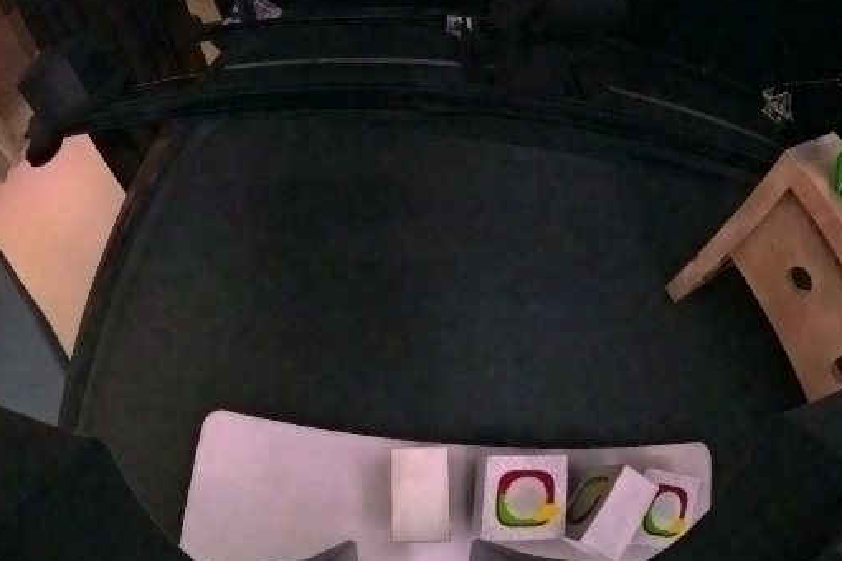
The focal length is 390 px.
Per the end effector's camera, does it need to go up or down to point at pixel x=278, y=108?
Move up in the image.
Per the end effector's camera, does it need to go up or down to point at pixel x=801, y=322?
Move up in the image.
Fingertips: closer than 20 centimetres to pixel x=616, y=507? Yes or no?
Yes
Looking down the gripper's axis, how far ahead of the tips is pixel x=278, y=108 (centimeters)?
I'd say 24.0 centimetres.
